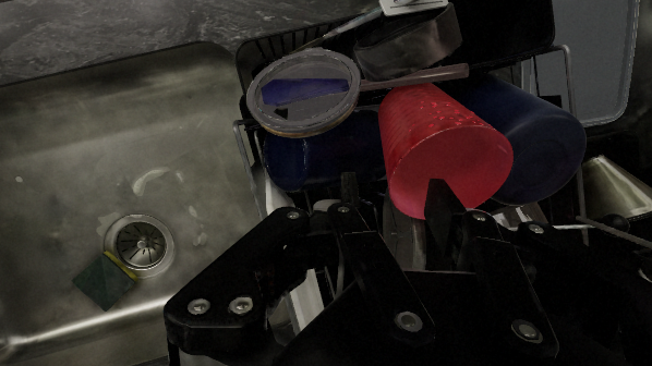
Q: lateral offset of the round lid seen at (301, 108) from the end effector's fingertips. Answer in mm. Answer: Probably 54mm to the left.
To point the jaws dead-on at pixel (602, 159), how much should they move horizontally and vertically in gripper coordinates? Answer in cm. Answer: Move the gripper 33.2cm to the right and 7.9cm down.
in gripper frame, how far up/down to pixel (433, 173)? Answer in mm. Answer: Move 24mm down.
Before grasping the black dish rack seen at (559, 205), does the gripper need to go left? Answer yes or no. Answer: no
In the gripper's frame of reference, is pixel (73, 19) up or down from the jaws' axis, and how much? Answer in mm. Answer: Shift 95mm up.
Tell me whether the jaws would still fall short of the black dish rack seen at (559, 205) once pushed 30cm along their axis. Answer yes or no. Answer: no
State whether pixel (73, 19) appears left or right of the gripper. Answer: Going by the photo, left.
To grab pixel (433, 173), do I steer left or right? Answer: I'm going with right.
